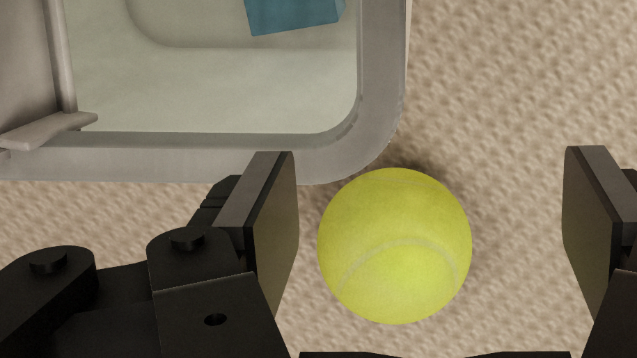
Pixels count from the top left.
the yellow tennis ball at x=386, y=225 observed depth (meters): 0.304
width of the yellow tennis ball at x=386, y=225 (meters): 0.065
